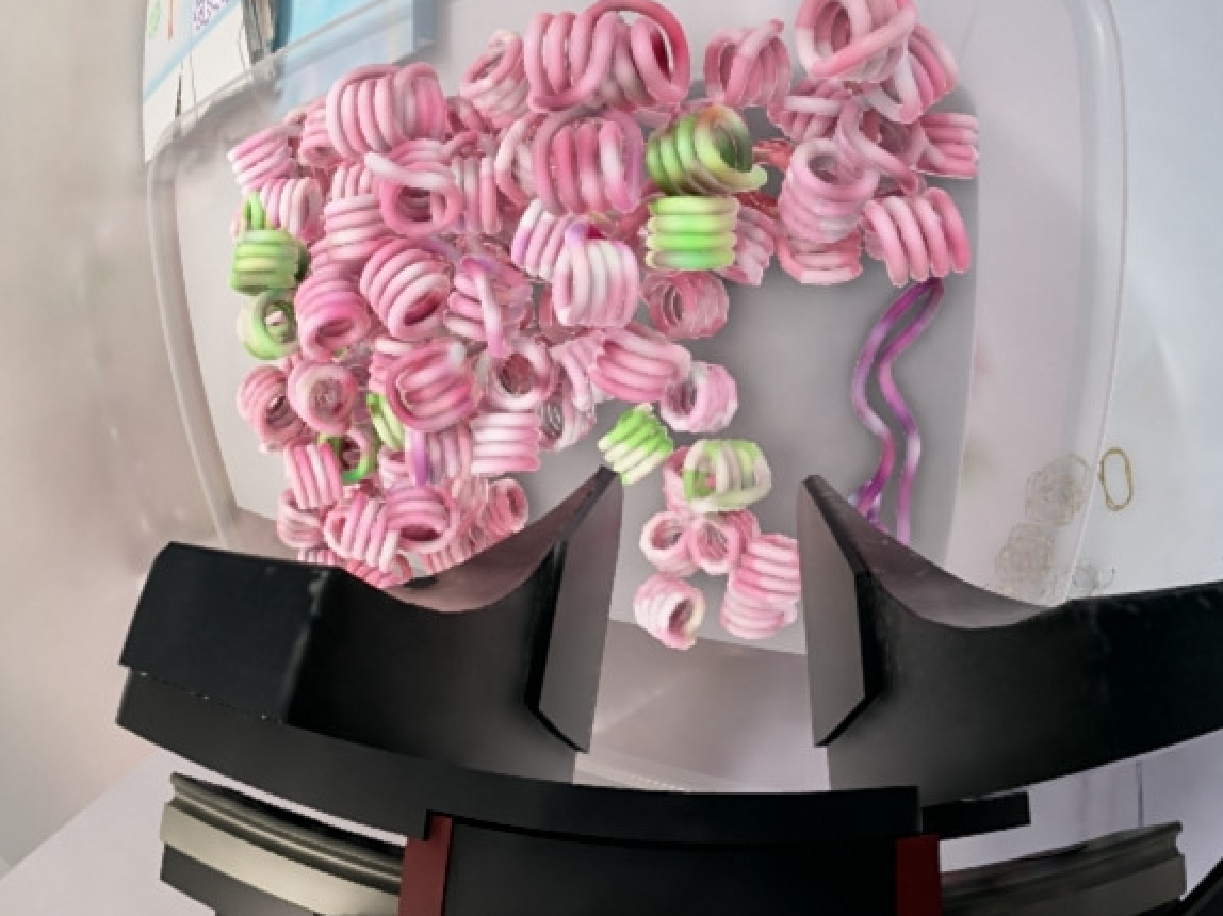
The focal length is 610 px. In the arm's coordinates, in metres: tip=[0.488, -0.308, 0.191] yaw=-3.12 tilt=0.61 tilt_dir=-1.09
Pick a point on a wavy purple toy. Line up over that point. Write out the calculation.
Wavy purple toy: pixel (859, 501)
Where the gripper would land: (812, 329)
Error right in the image ≈ 0.034 m
Error up in the image ≈ -0.081 m
Image right, in the arm's axes = (cos(yaw), sin(yaw)) = (cos(-3.12), sin(-3.12)) = (-1.000, -0.022)
Image up, in the arm's axes = (-sin(yaw), cos(yaw)) = (0.022, -1.000)
Move = error right × image right + error up × image up = 0.034 × (-1.000, -0.022) + (-0.081) × (0.022, -1.000) = (-0.036, 0.080) m
Goal = tip + move = (0.488, -0.308) + (-0.036, 0.080) = (0.452, -0.228) m
Distance to move = √((-0.036)² + 0.080²) = 0.088 m
Lined up before the move (within 0.02 m)? 0.088 ≥ 0.02, so no
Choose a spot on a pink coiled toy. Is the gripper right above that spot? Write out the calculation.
Pink coiled toy: pixel (403, 205)
Where the gripper would land: (812, 329)
Error right in the image ≈ -0.157 m
Error up in the image ≈ 0.064 m
Image right, in the arm's axes = (cos(yaw), sin(yaw)) = (cos(-3.12), sin(-3.12)) = (-1.000, -0.022)
Image up, in the arm's axes = (-sin(yaw), cos(yaw)) = (0.022, -1.000)
Move = error right × image right + error up × image up = -0.157 × (-1.000, -0.022) + 0.064 × (0.022, -1.000) = (0.158, -0.061) m
Goal = tip + move = (0.488, -0.308) + (0.158, -0.061) = (0.646, -0.369) m
Distance to move = √(0.158² + (-0.061)²) = 0.169 m
Lined up (within 0.02 m)? 0.169 ≥ 0.02, so no
